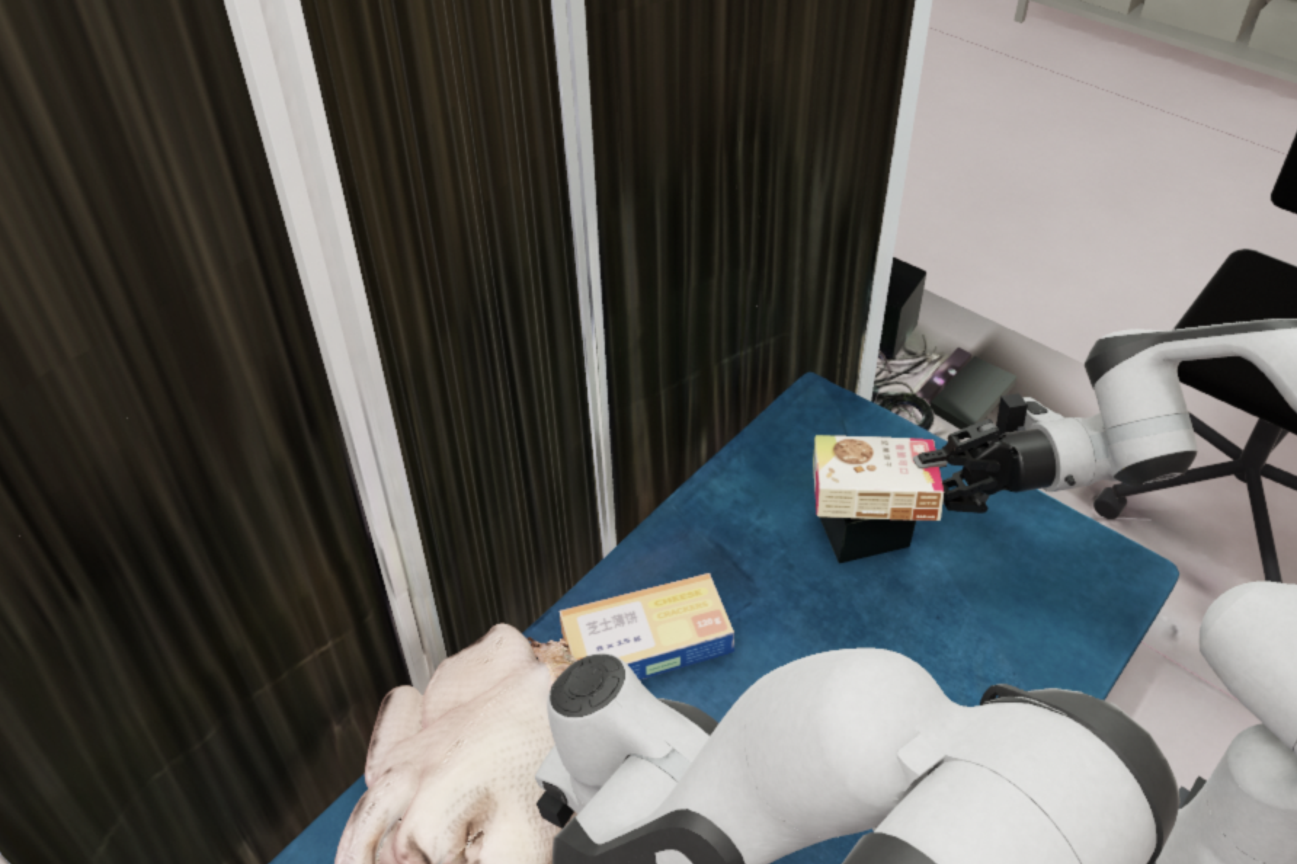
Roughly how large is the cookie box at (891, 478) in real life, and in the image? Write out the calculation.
Real size ≈ 15.3 cm
Edge pixels: (814, 476), (941, 480)
Apparent size = √((941 − 814)² + (480 − 476)²) = 127 px
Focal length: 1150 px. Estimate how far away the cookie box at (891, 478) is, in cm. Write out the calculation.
Depth = focal length × real size / apparent size = 1150 × 15.3 / 127 = 138.5 cm
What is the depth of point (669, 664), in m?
1.41
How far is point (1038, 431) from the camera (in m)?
1.44
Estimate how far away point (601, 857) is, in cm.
85.4
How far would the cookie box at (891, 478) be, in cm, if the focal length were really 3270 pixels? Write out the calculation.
Depth = focal length × real size / apparent size = 3270 × 15.3 / 127 = 393.9 cm
